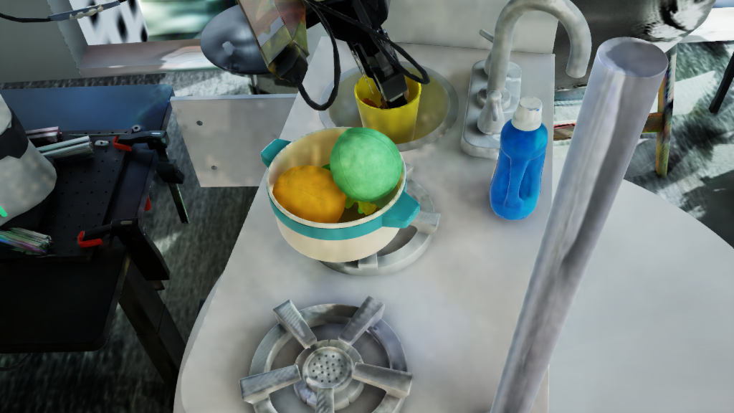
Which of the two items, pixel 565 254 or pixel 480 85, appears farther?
pixel 480 85

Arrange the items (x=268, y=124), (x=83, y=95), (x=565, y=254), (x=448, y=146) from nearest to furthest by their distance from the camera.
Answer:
1. (x=565, y=254)
2. (x=448, y=146)
3. (x=268, y=124)
4. (x=83, y=95)

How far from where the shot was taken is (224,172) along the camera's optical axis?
1068mm

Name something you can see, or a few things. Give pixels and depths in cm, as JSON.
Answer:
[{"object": "blue detergent bottle", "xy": [514, 167], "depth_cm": 59.1}, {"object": "green ball", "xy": [373, 158], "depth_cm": 55.9}]

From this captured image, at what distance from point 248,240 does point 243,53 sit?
172.0 centimetres

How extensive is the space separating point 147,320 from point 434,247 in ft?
3.078

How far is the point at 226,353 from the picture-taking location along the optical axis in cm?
57.2

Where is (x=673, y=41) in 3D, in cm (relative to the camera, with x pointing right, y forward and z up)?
(91.5, 198.6, 49.1)

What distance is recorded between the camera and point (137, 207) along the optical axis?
3.745ft

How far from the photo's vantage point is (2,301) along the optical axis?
3.356 ft

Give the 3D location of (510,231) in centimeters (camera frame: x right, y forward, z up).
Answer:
(14.0, 64.7, -2.4)

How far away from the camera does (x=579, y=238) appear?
0.302m

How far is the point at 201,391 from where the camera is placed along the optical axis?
1.800 feet

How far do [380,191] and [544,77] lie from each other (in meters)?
0.339

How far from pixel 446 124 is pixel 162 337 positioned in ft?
3.153

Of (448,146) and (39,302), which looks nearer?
(448,146)

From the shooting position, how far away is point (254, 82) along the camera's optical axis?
2.491m

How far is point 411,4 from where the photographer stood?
821 mm
